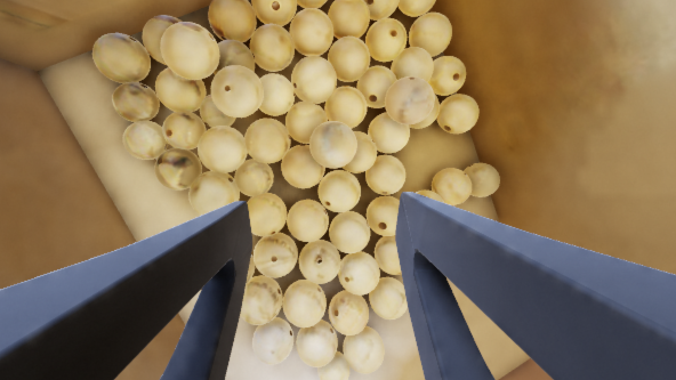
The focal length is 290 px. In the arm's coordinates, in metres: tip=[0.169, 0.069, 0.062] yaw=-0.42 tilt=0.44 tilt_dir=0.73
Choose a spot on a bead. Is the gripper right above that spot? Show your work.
Bead: pixel (231, 90)
Going straight down, the gripper lands at: (290, 179)
Offset right in the picture ≈ -0.034 m
Offset up in the picture ≈ 0.051 m
Picture right, in the arm's axes = (cos(yaw), sin(yaw)) = (cos(-0.42), sin(-0.42)) = (0.913, -0.408)
Picture up, in the arm's axes = (-sin(yaw), cos(yaw)) = (0.408, 0.913)
Move = offset right × picture right + offset up × picture up = -0.034 × (0.913, -0.408) + 0.051 × (0.408, 0.913) = (-0.010, 0.060) m
Goal = tip + move = (0.169, 0.069) + (-0.010, 0.060) = (0.159, 0.129) m
Length of the move = √((-0.010)² + 0.060²) = 0.061 m
Lined up (within 0.02 m)? 0.061 ≥ 0.02, so no
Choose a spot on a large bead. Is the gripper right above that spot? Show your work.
Large bead: pixel (324, 273)
Going straight down, the gripper lands at: (290, 179)
Offset right in the picture ≈ 0.021 m
Offset up in the picture ≈ -0.061 m
Picture right, in the arm's axes = (cos(yaw), sin(yaw)) = (cos(-0.42), sin(-0.42)) = (0.913, -0.408)
Picture up, in the arm's axes = (-sin(yaw), cos(yaw)) = (0.408, 0.913)
Move = offset right × picture right + offset up × picture up = 0.021 × (0.913, -0.408) + (-0.061) × (0.408, 0.913) = (-0.006, -0.064) m
Goal = tip + move = (0.169, 0.069) + (-0.006, -0.064) = (0.163, 0.005) m
Length of the move = √((-0.006)² + (-0.064)²) = 0.064 m
Lined up (within 0.02 m)? 0.064 ≥ 0.02, so no
